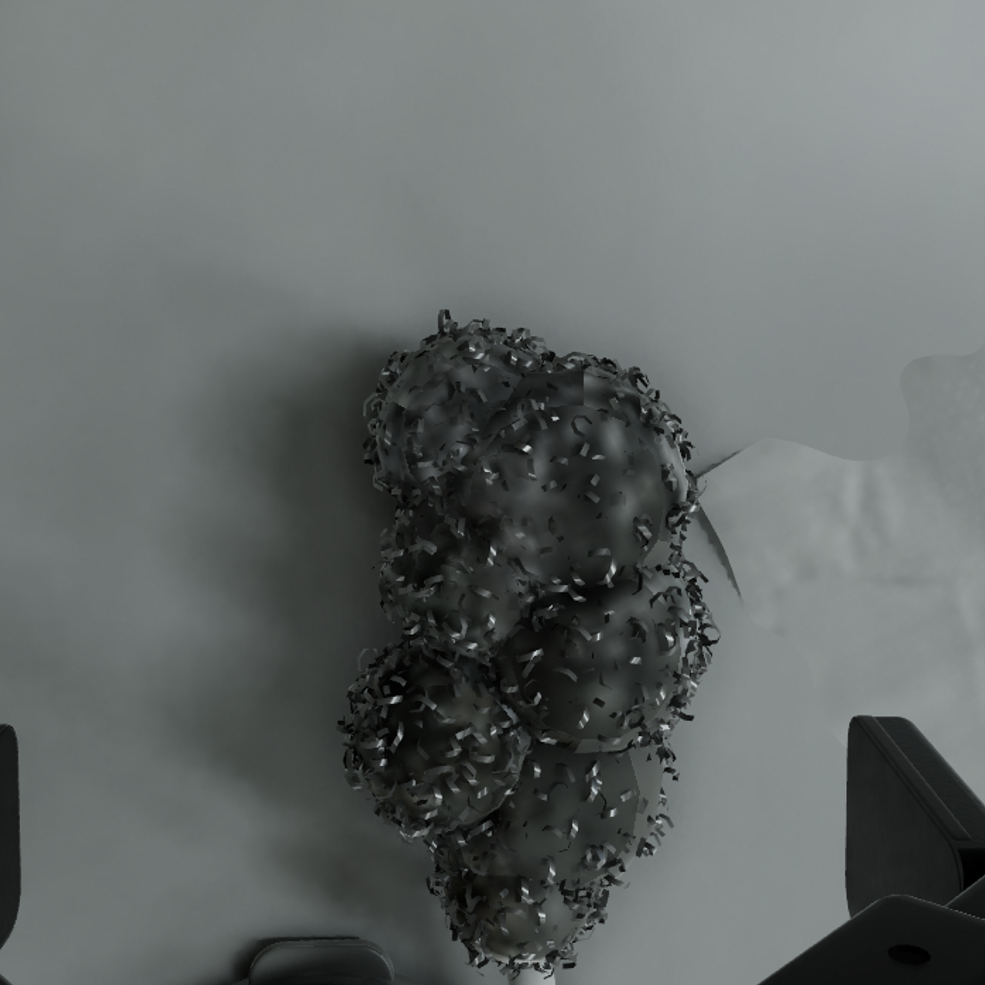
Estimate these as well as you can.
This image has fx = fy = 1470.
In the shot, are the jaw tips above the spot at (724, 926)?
yes

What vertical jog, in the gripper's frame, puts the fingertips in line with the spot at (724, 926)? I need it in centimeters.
down 7.7

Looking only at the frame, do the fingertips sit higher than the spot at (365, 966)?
yes

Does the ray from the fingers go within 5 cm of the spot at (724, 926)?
no

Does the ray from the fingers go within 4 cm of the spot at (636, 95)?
no

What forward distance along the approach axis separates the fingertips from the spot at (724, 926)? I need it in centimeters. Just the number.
12.0

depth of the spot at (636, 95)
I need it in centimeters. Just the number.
28.8

